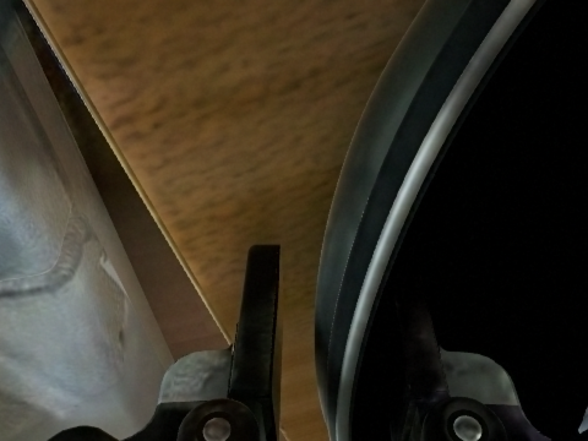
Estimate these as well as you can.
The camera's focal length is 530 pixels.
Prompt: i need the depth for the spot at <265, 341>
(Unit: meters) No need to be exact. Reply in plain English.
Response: From the lens, the spot at <265, 341> is about 0.09 m away.

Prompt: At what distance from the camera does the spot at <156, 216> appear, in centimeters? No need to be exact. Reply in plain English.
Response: From the viewpoint of this photo, the spot at <156, 216> is 12 cm away.

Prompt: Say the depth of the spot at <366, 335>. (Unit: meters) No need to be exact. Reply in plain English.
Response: The distance from the camera to the spot at <366, 335> is 0.08 m.

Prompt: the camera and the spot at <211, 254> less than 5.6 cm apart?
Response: No.

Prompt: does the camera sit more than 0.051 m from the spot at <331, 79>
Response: Yes.

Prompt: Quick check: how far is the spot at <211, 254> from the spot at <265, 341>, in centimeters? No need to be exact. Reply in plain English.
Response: The distance from the spot at <211, 254> to the spot at <265, 341> is 4 cm.

